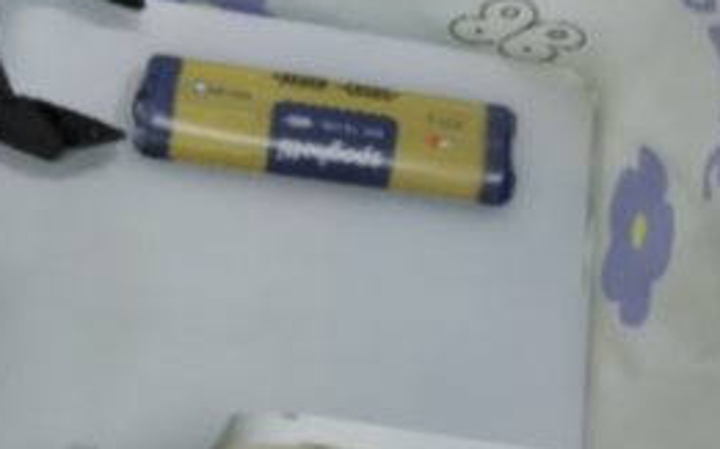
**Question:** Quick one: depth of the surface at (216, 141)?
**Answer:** 801 mm

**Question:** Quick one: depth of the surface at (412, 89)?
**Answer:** 871 mm

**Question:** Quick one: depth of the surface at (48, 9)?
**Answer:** 842 mm

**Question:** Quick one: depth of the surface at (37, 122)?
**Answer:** 688 mm

